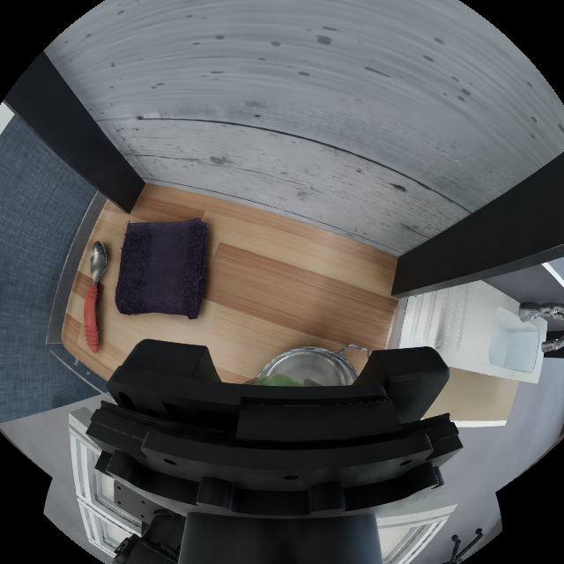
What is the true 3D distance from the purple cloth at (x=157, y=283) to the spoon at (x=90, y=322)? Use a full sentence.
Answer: distance from the purple cloth at (x=157, y=283) to the spoon at (x=90, y=322) is roughly 4.1 inches
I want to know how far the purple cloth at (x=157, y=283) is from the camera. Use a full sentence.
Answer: The purple cloth at (x=157, y=283) sits 8.2 inches from the camera.
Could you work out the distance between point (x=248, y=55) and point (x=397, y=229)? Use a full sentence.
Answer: distance from point (x=248, y=55) to point (x=397, y=229) is roughly 6.8 inches
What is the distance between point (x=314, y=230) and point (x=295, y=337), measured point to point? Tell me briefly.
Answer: Straight-line distance, point (x=314, y=230) to point (x=295, y=337): 4.4 inches.
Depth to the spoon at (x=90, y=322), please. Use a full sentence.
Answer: Judging by eye, the spoon at (x=90, y=322) is 7.7 inches from the camera.
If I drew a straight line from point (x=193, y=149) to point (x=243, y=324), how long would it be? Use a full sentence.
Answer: A string stretched from point (x=193, y=149) to point (x=243, y=324) would measure 6.5 inches.
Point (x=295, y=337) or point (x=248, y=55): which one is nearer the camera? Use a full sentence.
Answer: Comparing how far point (x=295, y=337) and point (x=248, y=55) are from the camera, the nearer is point (x=248, y=55).
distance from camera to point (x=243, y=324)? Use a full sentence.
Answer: The picture puts point (x=243, y=324) at a depth of 8.5 inches.
